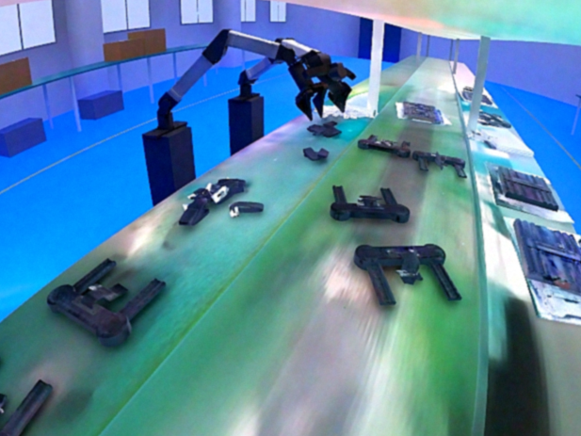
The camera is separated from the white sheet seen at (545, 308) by 531 mm.
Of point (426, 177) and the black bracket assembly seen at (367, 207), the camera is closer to the black bracket assembly seen at (367, 207).
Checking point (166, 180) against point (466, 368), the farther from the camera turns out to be point (166, 180).
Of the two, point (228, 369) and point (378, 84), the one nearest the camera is point (228, 369).
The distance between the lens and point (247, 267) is 622 mm.
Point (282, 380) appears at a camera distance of 425 mm.
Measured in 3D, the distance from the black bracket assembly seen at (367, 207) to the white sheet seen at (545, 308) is 422 mm.
